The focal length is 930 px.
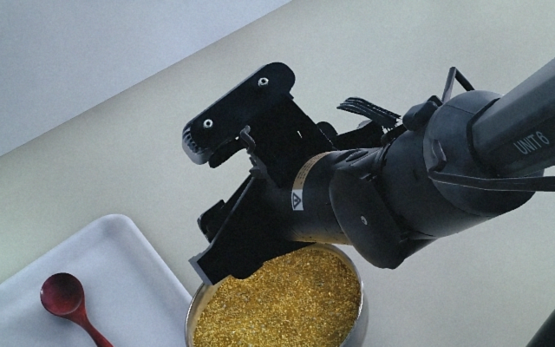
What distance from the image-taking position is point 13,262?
992 millimetres

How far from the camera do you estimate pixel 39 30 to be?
42.30 inches

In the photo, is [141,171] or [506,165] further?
[141,171]

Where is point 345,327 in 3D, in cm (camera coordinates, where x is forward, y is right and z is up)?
(71.0, 5.2, -11.8)

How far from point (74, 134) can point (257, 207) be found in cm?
56.5

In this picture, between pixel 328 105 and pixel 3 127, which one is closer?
pixel 328 105

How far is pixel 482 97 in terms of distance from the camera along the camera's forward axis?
0.410 m

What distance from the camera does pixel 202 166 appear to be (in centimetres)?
100.5

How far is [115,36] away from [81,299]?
360 mm

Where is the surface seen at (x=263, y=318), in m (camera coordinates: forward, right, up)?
(0.748, -0.012, -0.117)

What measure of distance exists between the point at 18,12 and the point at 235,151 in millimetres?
567

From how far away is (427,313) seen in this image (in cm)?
77.1

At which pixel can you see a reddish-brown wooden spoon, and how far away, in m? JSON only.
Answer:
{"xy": [54, 298], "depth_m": 0.911}

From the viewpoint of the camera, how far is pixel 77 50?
3.632 ft

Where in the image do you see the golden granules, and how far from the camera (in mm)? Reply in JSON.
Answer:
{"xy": [262, 325], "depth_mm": 741}

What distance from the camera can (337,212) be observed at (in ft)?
1.648

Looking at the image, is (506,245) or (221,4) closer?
(506,245)

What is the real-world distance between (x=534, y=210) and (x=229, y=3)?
50.4cm

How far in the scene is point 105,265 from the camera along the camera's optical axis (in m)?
0.938
